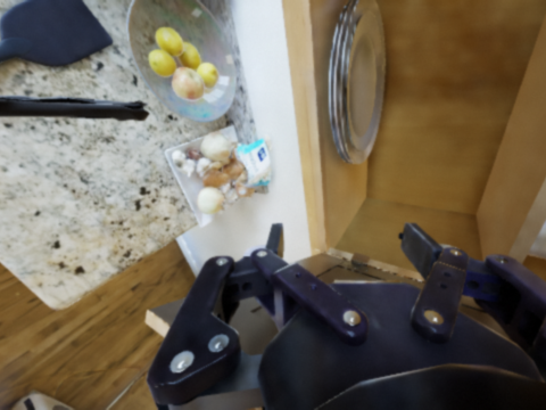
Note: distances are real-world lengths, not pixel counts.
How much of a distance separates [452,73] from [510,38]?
94mm

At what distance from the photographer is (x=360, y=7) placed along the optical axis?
0.306m

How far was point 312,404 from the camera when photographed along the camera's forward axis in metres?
0.053

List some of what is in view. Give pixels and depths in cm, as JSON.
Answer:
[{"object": "yellow fruit", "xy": [162, 60], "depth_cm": 59.2}, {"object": "plate", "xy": [369, 75], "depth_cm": 39.0}, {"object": "onion", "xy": [207, 202], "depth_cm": 73.9}, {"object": "black spatula", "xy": [23, 26], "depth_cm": 47.2}]

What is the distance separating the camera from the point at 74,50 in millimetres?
524

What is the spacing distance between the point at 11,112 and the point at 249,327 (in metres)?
0.173

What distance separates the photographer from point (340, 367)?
0.060m

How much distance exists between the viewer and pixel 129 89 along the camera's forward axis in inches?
23.95

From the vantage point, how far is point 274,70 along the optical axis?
0.666 m

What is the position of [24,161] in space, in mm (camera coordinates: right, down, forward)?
(-460, -84, 508)

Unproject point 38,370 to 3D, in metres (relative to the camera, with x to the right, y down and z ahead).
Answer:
(-1.175, 0.858, 1.364)

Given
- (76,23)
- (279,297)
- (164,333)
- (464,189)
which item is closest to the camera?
(279,297)

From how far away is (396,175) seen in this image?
57.6 centimetres

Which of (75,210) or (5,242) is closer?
(5,242)

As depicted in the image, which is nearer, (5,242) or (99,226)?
(5,242)

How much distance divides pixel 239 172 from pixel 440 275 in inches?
30.36

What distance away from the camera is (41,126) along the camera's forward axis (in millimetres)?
515

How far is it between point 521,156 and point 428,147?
21.5 centimetres
